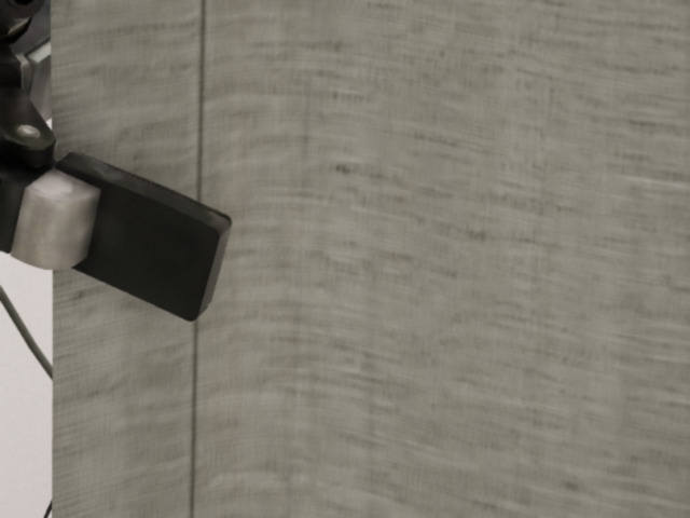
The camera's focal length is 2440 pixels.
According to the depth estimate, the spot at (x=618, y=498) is 0.55 m from the camera.
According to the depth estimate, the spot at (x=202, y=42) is 0.52 m from the camera.
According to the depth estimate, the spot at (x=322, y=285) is 0.55 m from the camera.
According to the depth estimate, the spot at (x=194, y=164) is 0.53 m from the camera.
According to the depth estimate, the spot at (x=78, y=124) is 0.51 m from the camera.
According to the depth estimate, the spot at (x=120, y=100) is 0.52 m from the camera.
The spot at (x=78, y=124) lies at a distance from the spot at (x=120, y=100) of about 0.01 m.
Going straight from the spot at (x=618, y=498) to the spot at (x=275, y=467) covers 0.08 m.
